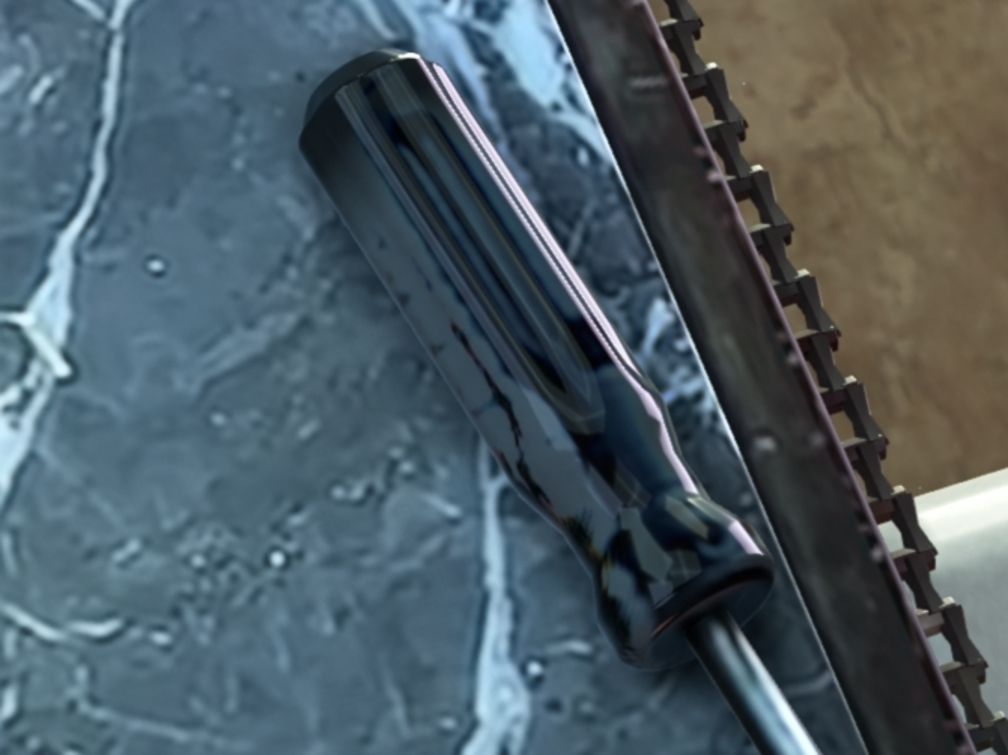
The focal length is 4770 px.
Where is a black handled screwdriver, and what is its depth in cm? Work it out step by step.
Position in the image: (440, 215)
Edges: (499, 464), (642, 369)
Apparent size = sqrt((642 - 499)^2 + (464 - 369)^2) = 172 px
True size: about 2.0 cm
Distance from the camera = focal length * true size / apparent size = 4770 * 2.0 / 172 = 55.5 cm
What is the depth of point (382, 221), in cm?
55.6
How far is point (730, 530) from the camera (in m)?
0.537
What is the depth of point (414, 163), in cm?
55.5
